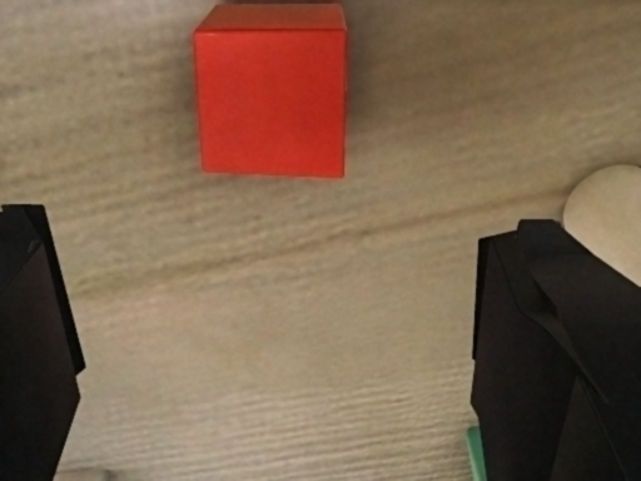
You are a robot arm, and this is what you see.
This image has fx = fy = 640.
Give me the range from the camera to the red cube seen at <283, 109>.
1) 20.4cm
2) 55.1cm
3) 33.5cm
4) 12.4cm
4) 12.4cm
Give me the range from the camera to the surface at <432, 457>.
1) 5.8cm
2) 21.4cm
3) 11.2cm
2) 21.4cm
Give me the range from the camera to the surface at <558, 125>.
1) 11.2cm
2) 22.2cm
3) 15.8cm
3) 15.8cm
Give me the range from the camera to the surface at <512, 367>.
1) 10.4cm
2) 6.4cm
2) 6.4cm
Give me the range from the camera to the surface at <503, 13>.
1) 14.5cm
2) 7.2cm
1) 14.5cm
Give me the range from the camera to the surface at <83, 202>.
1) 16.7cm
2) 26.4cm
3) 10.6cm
1) 16.7cm
